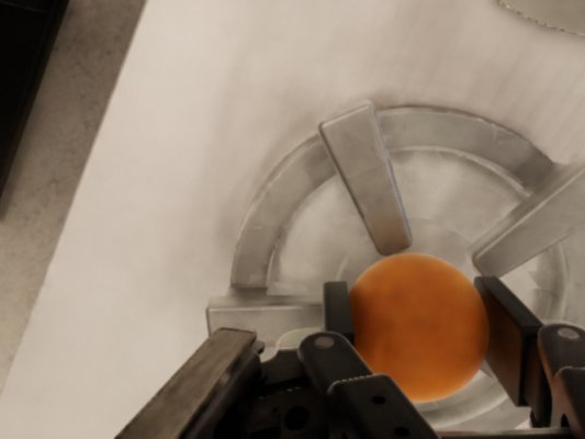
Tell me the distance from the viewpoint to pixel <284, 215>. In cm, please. Maybe 18.3cm.
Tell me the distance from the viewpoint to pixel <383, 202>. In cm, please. Maybe 16.7cm.
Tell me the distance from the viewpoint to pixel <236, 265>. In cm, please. Maybe 18.8cm.
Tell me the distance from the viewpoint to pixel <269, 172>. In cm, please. Maybe 19.1cm.
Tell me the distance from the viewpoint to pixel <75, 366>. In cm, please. Maybe 21.3cm.
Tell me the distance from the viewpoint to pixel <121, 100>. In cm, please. Maybe 18.7cm.
